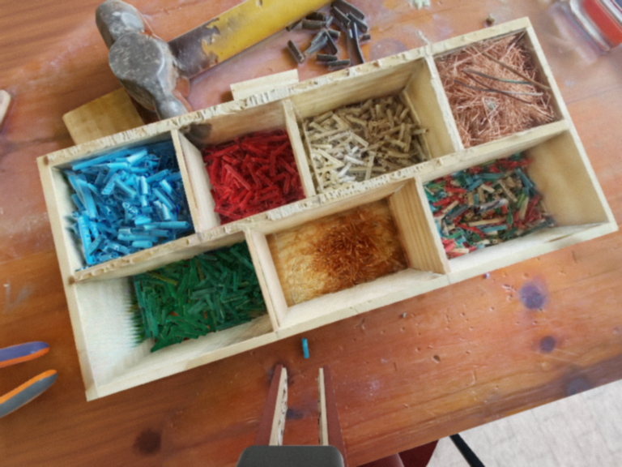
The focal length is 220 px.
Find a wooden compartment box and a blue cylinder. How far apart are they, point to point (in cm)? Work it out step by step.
Wooden compartment box: at (122, 332), depth ≈ 14.2 cm
Blue cylinder: at (89, 199), depth ≈ 12.9 cm
Offset in the image plane ≈ 8.5 cm
Depth offset = 14.2 − 12.9 = 1.3 cm
Straight-line distance = √(offset in the image plane² + depth offset²) = √(8.5² + 1.3²) = 8.6 cm
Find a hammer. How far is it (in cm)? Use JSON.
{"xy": [176, 58], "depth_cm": 17.3}
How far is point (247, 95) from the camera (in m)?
0.194
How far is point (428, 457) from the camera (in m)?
0.674
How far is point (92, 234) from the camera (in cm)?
13.3
